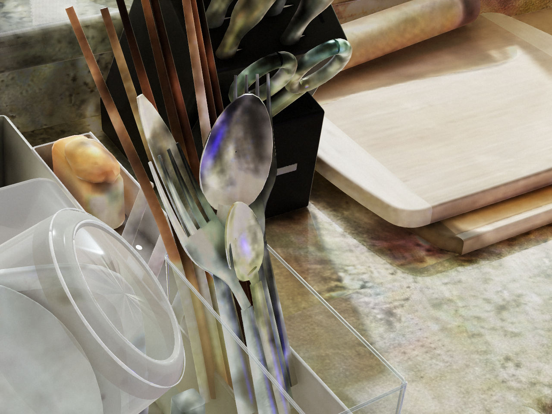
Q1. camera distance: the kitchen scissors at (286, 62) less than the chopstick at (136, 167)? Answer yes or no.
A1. No.

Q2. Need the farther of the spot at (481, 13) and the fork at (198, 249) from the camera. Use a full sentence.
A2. Of the spot at (481, 13) and the fork at (198, 249), the one farther from the camera is the spot at (481, 13).

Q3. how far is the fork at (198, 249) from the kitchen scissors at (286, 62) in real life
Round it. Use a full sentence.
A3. The distance from the kitchen scissors at (286, 62) to the fork at (198, 249) is 22cm.

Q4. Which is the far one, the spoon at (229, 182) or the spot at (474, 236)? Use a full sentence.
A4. Comparing the spot at (474, 236) and the spoon at (229, 182), the more distant object is the spot at (474, 236).

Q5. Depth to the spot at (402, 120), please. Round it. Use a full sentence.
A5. The spot at (402, 120) has a depth from the camera of 94cm.

